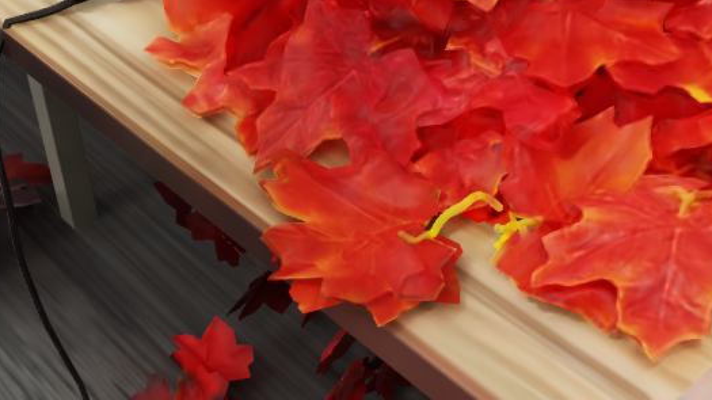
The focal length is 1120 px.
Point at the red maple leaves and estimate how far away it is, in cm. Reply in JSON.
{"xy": [227, 362], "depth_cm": 149.3}
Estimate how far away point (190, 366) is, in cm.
145.2
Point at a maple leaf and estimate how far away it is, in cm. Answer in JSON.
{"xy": [342, 201], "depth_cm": 61.5}
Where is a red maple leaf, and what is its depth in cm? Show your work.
Pixel: (342, 88)
Endpoints: (280, 81), (417, 136)
Span in pixels = sqrt((417 - 280)^2 + (136 - 81)^2) = 148 px
Real span ≈ 9.1 cm
Depth = focal length * real span / span in pixels = 1120 * 9.1 / 148 = 68.9 cm
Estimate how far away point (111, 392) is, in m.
1.508
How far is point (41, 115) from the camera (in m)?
1.695
